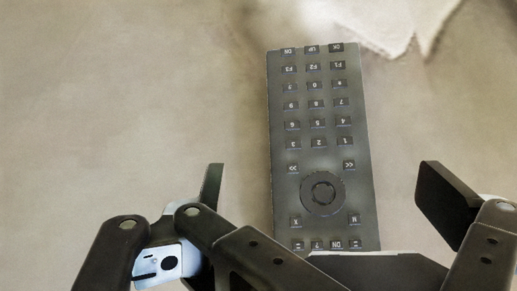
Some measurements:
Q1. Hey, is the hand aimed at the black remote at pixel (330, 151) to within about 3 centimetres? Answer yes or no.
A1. yes

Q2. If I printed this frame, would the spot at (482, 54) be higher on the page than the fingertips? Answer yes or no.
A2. Yes.

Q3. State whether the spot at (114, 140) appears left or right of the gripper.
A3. For the spot at (114, 140), it's left.

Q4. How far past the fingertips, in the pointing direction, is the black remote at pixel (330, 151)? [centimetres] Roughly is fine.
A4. Approx. 2 centimetres.

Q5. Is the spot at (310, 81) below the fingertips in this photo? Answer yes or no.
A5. No.

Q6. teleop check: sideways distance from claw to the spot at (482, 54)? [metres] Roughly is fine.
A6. 0.14 metres to the right to line up with the spot at (482, 54).

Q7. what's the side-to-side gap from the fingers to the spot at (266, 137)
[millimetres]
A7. 21 millimetres to the left to line up with the spot at (266, 137).

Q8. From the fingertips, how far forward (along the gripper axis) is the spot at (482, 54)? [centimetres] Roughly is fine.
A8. Estimated 11 centimetres.

